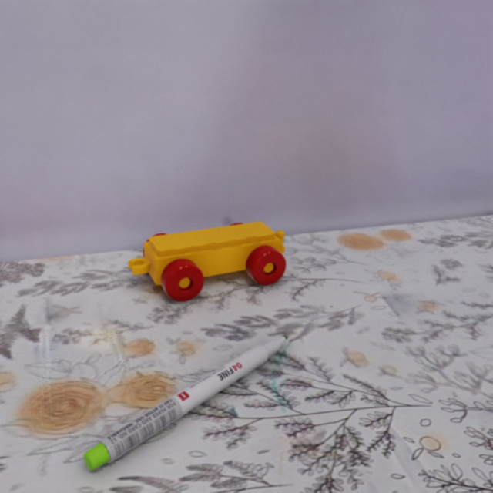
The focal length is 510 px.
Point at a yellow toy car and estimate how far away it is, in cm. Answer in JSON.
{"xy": [184, 263], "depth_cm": 34.1}
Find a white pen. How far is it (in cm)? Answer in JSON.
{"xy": [93, 460], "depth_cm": 21.3}
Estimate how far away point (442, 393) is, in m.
0.27
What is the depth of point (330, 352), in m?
0.30
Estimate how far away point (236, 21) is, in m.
0.42
